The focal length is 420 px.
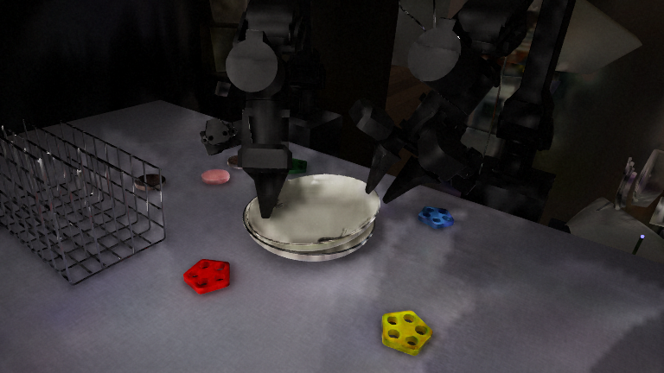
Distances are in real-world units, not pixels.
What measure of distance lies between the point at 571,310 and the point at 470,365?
0.166 m

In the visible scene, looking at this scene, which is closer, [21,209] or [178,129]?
[21,209]

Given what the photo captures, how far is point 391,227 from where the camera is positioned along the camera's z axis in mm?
620

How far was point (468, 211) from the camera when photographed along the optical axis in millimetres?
680

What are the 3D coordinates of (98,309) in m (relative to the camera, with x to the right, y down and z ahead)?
(-0.242, 0.128, 0.440)

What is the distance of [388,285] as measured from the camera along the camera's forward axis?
0.507m

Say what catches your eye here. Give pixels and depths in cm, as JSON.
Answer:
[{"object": "wire dish rack", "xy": [27, 154], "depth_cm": 40.4}, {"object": "yellow pentagon block", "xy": [409, 334], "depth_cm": 43.0}, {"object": "blue pentagon block", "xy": [438, 219], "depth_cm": 63.7}, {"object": "pink round disc", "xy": [217, 180], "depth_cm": 69.4}, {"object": "red pentagon block", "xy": [214, 274], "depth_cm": 49.0}]

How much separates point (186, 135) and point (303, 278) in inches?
19.71

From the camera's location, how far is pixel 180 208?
624mm

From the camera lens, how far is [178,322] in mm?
433

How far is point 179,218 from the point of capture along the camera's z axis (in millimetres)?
601

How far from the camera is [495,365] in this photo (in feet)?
1.359

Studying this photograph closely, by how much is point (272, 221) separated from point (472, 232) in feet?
0.956

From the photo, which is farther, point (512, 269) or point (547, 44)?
point (547, 44)

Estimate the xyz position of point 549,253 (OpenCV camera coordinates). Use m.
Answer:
(0.303, 0.093, 0.592)

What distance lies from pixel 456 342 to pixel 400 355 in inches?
2.50

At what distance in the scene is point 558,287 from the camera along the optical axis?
1.732ft

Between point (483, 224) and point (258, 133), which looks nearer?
point (258, 133)
